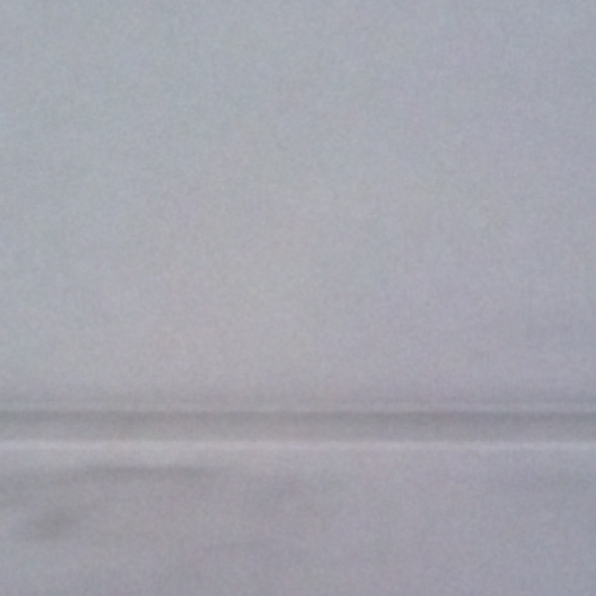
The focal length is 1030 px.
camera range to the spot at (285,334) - 109 mm
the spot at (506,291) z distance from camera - 111 mm
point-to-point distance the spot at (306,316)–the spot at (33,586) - 39 mm
